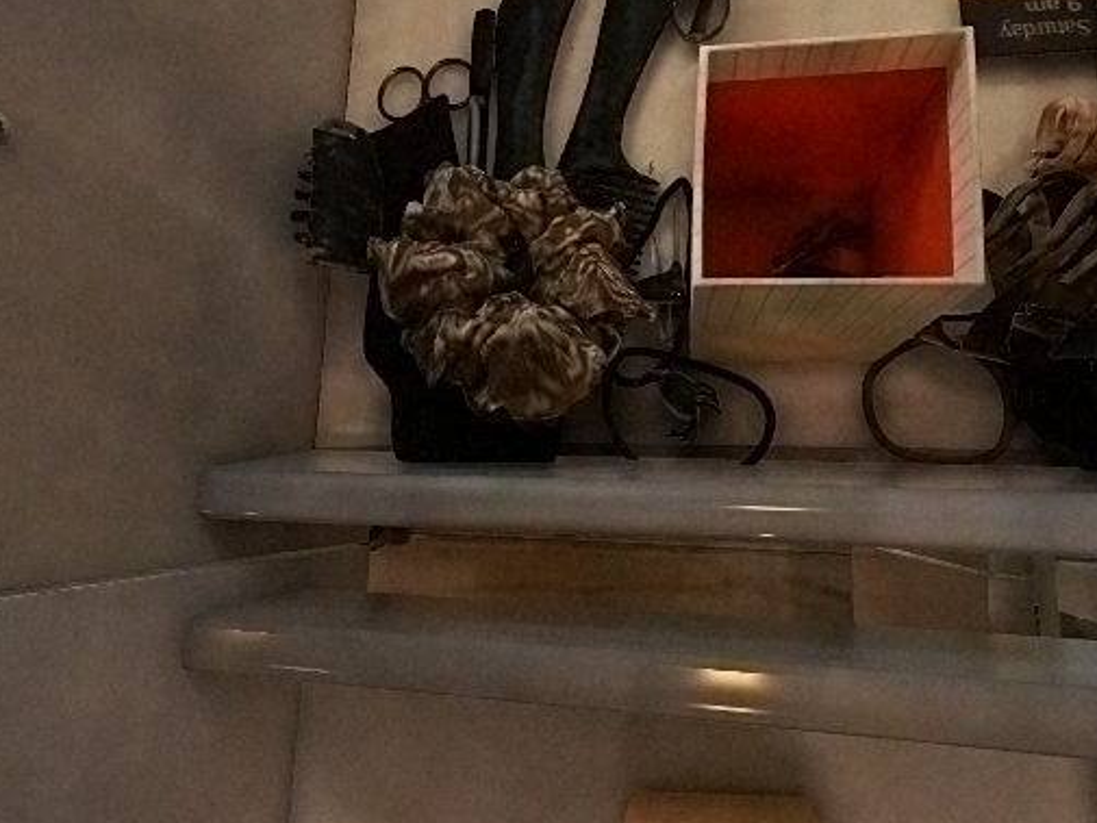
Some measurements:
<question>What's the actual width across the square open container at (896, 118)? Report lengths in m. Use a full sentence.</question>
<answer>The square open container at (896, 118) is roughly 0.072 m across.</answer>
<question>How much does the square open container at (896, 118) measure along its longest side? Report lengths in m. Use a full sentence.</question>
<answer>Along its longest axis, the square open container at (896, 118) measures 0.106 m.</answer>
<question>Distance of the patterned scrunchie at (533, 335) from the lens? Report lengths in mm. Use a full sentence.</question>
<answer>The patterned scrunchie at (533, 335) sits 192 mm from the camera.</answer>
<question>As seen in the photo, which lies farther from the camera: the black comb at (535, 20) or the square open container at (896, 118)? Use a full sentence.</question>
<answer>Between the black comb at (535, 20) and the square open container at (896, 118), the greater distance from the camera belongs to the black comb.</answer>
